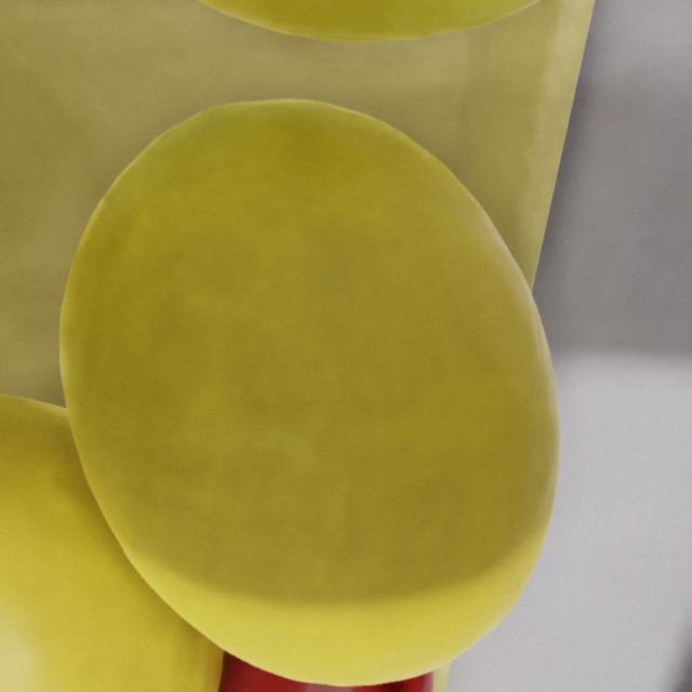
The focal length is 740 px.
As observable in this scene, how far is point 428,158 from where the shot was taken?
0.080 meters

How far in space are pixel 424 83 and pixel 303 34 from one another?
3.8 centimetres

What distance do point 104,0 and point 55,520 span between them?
0.072m

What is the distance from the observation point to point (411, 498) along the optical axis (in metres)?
0.069

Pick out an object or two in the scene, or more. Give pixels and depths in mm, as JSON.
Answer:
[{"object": "yellow lemon", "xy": [292, 467], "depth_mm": 66}]

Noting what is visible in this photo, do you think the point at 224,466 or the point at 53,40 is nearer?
the point at 224,466

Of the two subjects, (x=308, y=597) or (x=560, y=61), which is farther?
(x=560, y=61)

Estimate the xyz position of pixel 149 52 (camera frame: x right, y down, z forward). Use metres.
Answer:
(-0.028, -0.042, 0.107)

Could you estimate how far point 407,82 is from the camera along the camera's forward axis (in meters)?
0.106

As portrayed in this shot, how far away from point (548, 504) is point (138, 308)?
0.050 m

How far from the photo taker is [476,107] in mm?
106

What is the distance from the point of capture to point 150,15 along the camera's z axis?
0.104 meters

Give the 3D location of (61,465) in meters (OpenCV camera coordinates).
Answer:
(-0.038, 0.016, 0.100)

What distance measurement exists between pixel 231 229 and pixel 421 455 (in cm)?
2.7

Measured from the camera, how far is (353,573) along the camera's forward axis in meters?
0.070

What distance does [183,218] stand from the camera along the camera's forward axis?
69mm

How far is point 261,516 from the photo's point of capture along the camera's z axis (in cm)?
6.8

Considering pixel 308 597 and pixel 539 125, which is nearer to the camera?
pixel 308 597
